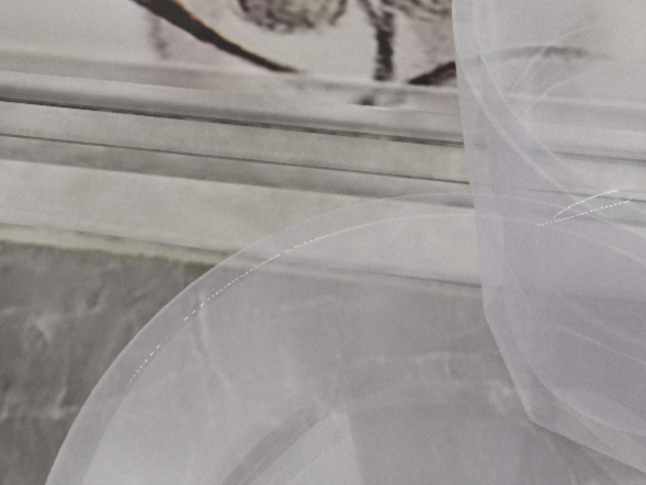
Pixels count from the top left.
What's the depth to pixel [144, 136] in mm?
273 millimetres
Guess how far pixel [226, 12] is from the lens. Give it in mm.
298 millimetres
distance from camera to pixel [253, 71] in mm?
317 millimetres
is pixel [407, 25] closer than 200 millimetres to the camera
No
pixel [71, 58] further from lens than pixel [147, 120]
Yes
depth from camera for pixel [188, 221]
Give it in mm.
257 millimetres
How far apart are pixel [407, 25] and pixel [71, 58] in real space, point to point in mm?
109 millimetres
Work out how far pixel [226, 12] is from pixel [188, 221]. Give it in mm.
75 millimetres
